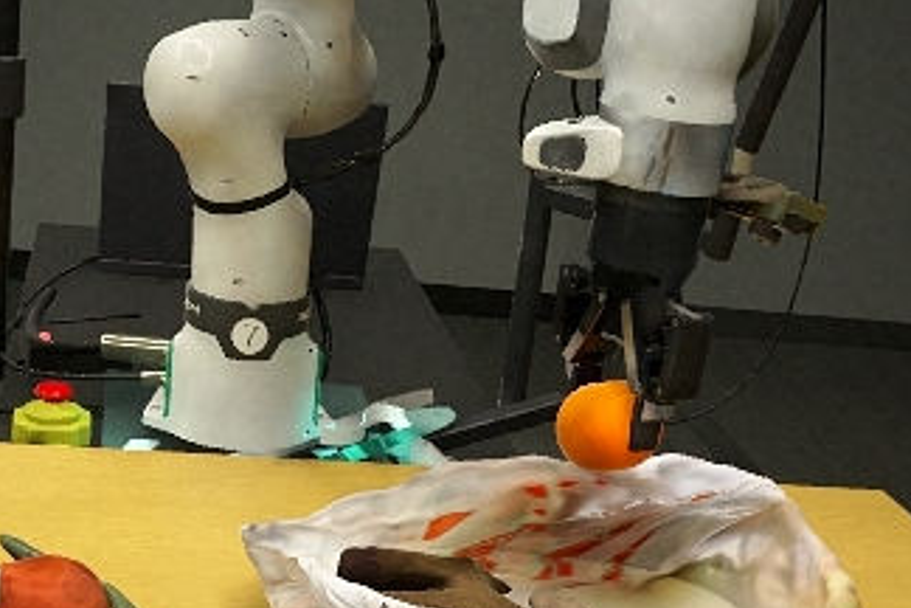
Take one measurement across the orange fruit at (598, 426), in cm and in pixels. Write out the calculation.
Physical size ≈ 6.1 cm
Endpoints: (584, 385), (614, 469)
Size in the image = √((614 - 584)² + (469 - 385)²) = 89 px
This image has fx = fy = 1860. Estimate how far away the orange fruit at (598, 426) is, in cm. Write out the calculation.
Distance from the camera = focal length × physical size / size in the image = 1860 × 6.1 / 89 = 127.5 cm
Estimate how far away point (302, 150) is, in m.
2.407
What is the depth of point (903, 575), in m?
1.552
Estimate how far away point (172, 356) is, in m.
1.773
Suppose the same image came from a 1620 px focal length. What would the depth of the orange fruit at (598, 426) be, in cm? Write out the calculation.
Distance from the camera = focal length × physical size / size in the image = 1620 × 6.1 / 89 = 111.0 cm
